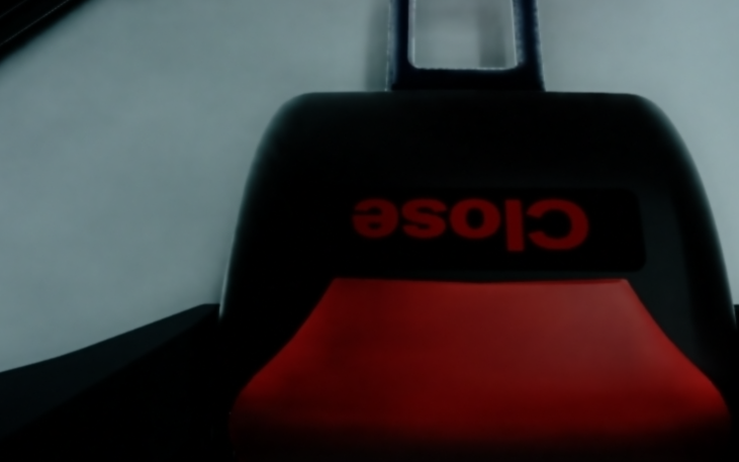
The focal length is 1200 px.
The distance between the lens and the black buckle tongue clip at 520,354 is 0.107 m.
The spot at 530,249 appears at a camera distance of 0.110 m.
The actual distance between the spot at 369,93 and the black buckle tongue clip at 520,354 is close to 0.040 m.
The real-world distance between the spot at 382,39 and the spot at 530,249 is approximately 0.075 m.
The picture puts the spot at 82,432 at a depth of 0.079 m.
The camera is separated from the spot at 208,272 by 0.150 m.
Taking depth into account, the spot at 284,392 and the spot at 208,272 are 0.045 m apart.
